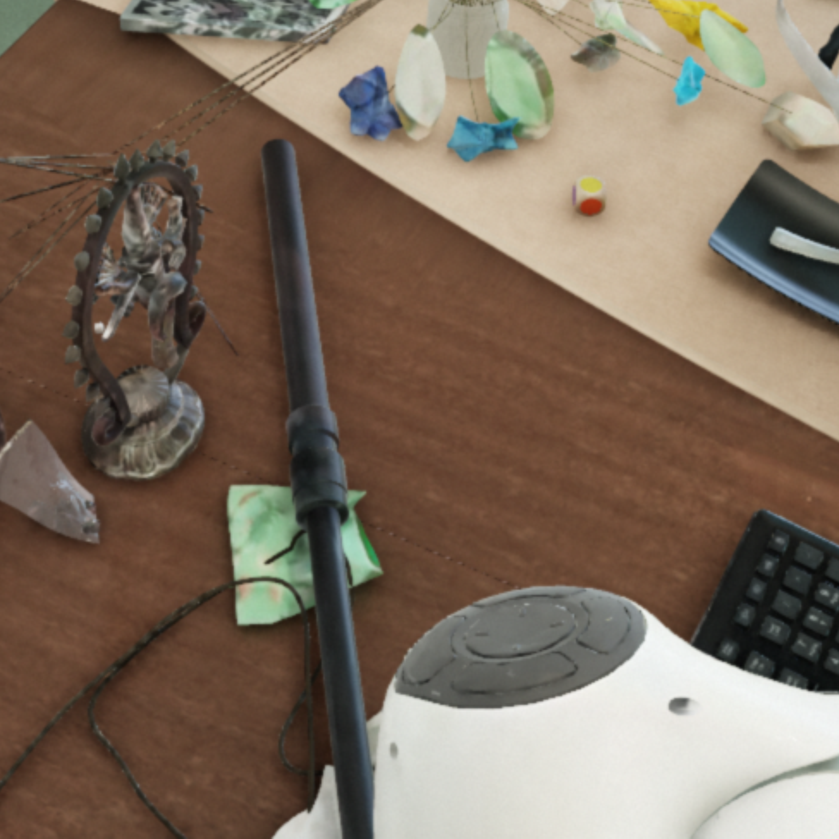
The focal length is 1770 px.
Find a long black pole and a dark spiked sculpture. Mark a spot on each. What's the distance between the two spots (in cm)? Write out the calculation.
Long black pole: pixel (322, 509), depth ≈ 100.0 cm
Dark spiked sculpture: pixel (146, 422), depth ≈ 106.5 cm
Offset across the image ≈ 11.5 cm
Depth offset = 106.5 - 100.0 = 6.5 cm
Distance = sqrt(offset across the image^2 + depth offset^2) = sqrt(11.5^2 + 6.5^2) = 13.2 cm
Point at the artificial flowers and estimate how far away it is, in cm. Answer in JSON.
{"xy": [470, 16], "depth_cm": 128.8}
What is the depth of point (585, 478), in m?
1.081
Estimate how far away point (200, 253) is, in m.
1.204
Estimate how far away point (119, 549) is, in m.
1.035
